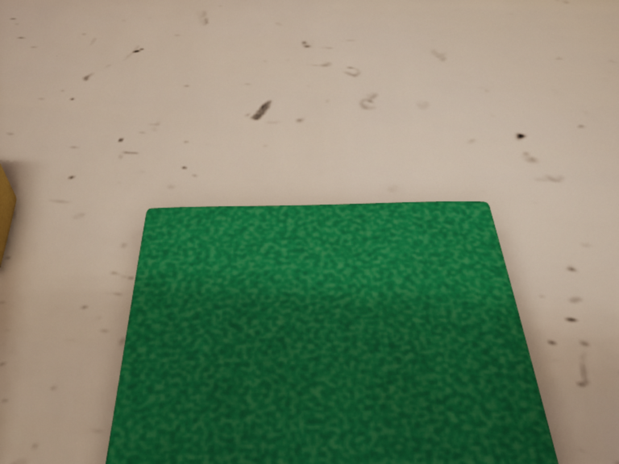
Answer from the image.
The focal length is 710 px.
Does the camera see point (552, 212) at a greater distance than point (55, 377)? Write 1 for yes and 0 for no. 1
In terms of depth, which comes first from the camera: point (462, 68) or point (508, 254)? point (508, 254)
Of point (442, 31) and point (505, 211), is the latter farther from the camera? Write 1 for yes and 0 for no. 0
